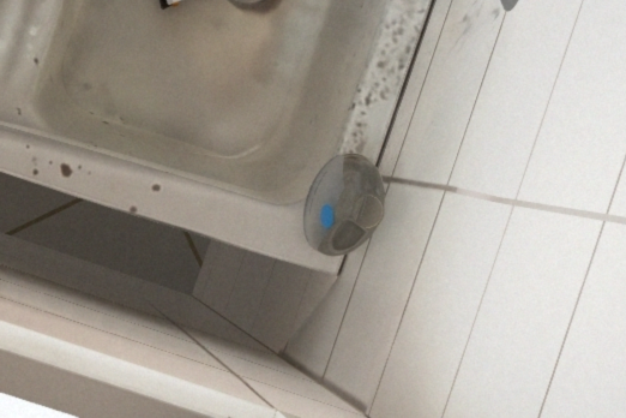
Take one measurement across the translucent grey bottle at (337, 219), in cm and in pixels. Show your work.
True size: about 9.5 cm
Opposite edges: (321, 253), (368, 158)
Size in the image = sqrt((368 - 321)^2 + (253 - 158)^2) = 106 px
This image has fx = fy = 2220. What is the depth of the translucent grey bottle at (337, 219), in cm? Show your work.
Depth = focal length * true size / size in the image = 2220 * 9.5 / 106 = 199.0 cm
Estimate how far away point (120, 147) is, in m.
2.073
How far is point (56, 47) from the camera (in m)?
2.109
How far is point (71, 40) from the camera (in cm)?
220.3
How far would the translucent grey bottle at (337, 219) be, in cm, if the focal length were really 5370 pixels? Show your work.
Depth = focal length * true size / size in the image = 5370 * 9.5 / 106 = 481.3 cm
